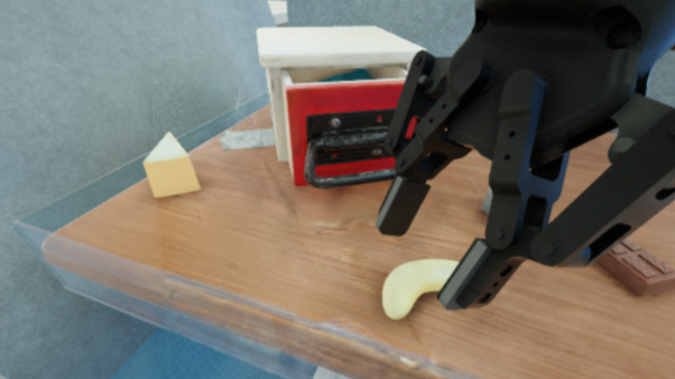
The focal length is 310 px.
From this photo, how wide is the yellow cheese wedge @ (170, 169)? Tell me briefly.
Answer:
34mm wide.
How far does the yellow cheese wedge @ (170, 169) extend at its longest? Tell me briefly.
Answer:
Around 49mm long.
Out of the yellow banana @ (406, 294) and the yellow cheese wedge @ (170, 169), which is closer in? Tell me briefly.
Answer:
Should be the yellow banana.
